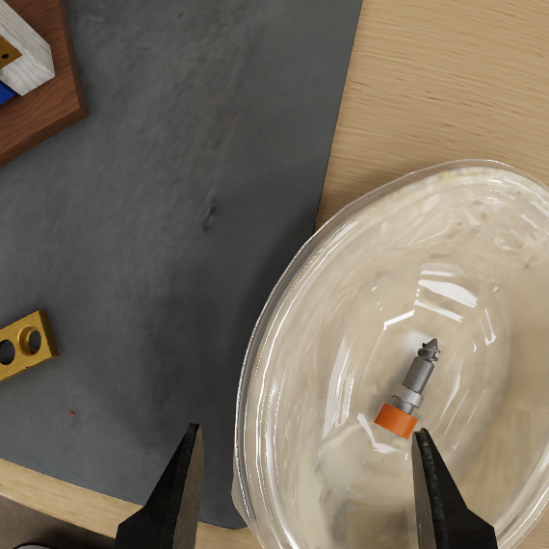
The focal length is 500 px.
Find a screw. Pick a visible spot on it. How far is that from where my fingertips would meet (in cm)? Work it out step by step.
Where the fingertips would meet: pixel (307, 426), depth ≈ 13.2 cm
Screw: pixel (391, 420), depth ≈ 25.1 cm
Forward = object depth - fingertip depth = 25.1 - 13.2 = 11.9 cm
Right of the fingertips ≈ 4.0 cm
Down from the fingertips ≈ 1.7 cm
Straight-line distance = √(forward² + right² + down²) = √(11.9² + 4.0² + 1.7²) = 12.7 cm
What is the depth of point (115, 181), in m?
0.28
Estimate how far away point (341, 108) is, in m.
0.28
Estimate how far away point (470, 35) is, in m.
0.27
